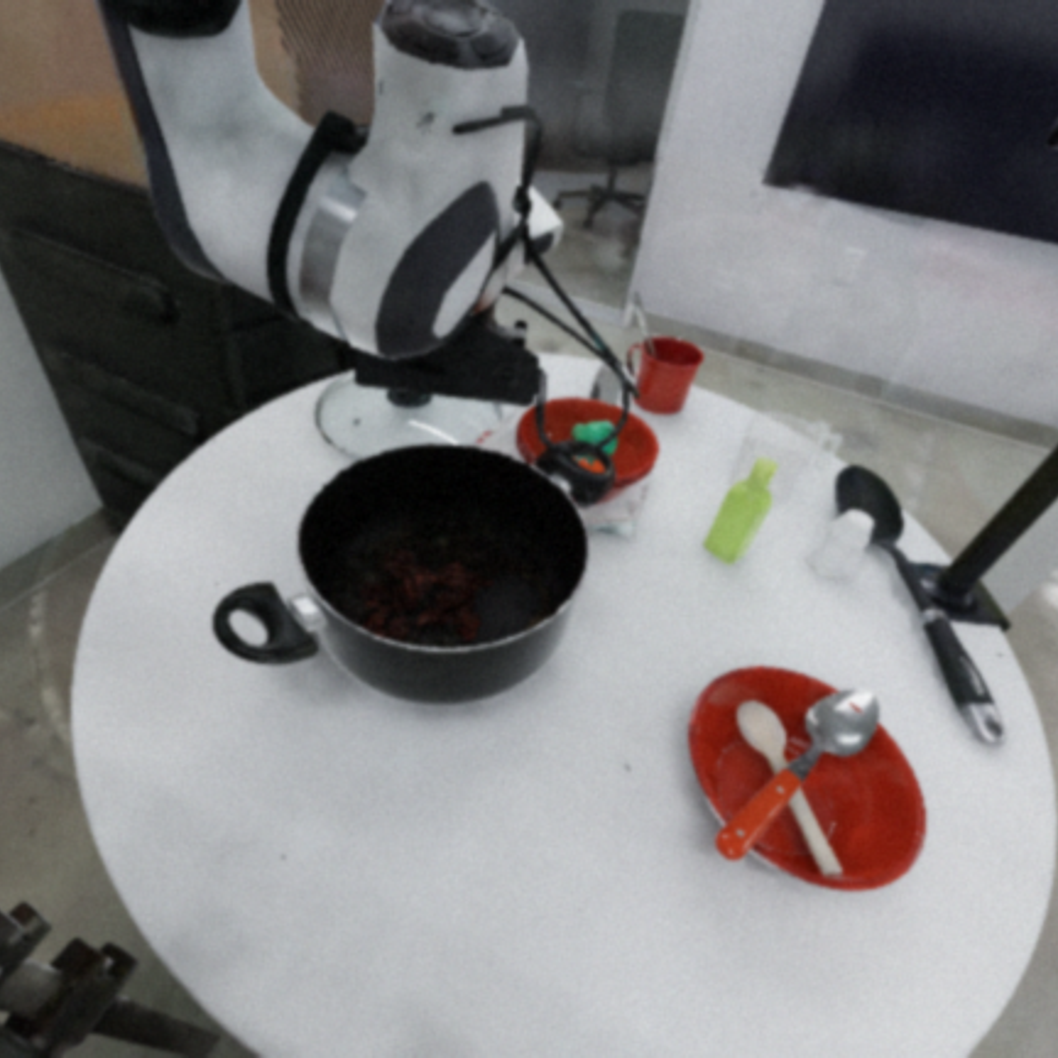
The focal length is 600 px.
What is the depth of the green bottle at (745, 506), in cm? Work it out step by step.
Physical span ≈ 12.1 cm
Edges: (720, 558), (770, 457)
Span in pixels = √((770 - 720)² + (558 - 457)²) = 113 px
Distance = focal length · physical span / span in pixels = 600 · 12.1 / 113 = 64.2 cm
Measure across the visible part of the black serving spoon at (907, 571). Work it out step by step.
Physical span ≈ 33.0 cm
Edges: (845, 468), (1006, 734)
Span in pixels = √((1006 - 845)² + (734 - 468)²) = 311 px
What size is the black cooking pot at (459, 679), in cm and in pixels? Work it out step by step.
Physical span ≈ 25.9 cm
Edges: (299, 522), (577, 595)
Span in pixels = √((577 - 299)² + (595 - 522)²) = 287 px
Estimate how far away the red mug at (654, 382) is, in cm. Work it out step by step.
Physical span ≈ 11.5 cm
Edges: (644, 410), (671, 338)
Span in pixels = √((671 - 644)² + (410 - 338)²) = 77 px
Distance = focal length · physical span / span in pixels = 600 · 11.5 / 77 = 89.6 cm
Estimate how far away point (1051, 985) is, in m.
1.020
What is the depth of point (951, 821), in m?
0.468
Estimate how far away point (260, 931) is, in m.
0.383
